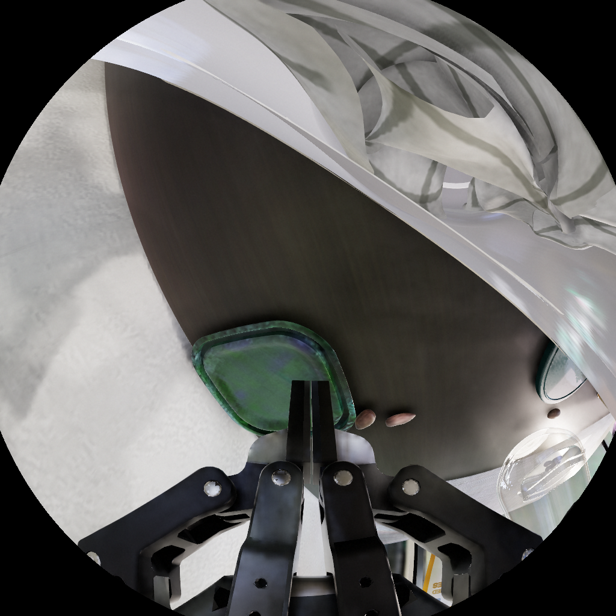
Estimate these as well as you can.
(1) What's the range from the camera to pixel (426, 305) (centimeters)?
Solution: 9.4
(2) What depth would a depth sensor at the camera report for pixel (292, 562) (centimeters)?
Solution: 2.6
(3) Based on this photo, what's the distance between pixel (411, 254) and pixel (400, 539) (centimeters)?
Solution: 53.1
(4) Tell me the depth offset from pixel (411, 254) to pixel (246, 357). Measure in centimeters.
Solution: 3.8
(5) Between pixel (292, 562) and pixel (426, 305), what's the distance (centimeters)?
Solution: 10.4
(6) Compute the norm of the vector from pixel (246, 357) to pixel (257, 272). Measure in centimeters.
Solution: 5.0
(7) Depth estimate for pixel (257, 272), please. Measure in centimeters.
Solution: 10.5
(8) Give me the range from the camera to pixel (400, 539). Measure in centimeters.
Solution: 25.8
